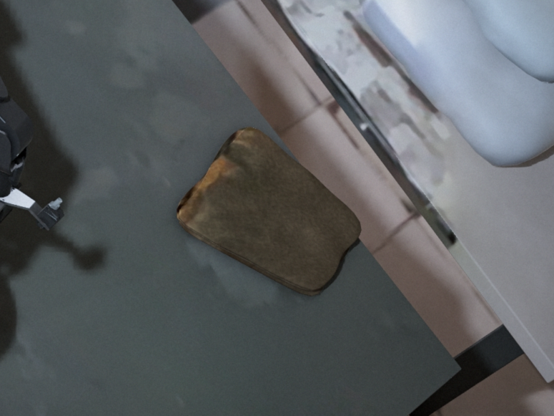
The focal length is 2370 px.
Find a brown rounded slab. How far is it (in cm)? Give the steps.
Location: (304, 237)
Opposite edges: (208, 169), (337, 267)
Apparent size = sqrt((337 - 208)^2 + (267 - 169)^2) = 162 px
Real size ≈ 25.4 cm
Distance = focal length * real size / apparent size = 2370 * 25.4 / 162 = 371.6 cm
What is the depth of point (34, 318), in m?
3.370
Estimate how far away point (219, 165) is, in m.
3.654
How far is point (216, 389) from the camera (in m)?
3.477
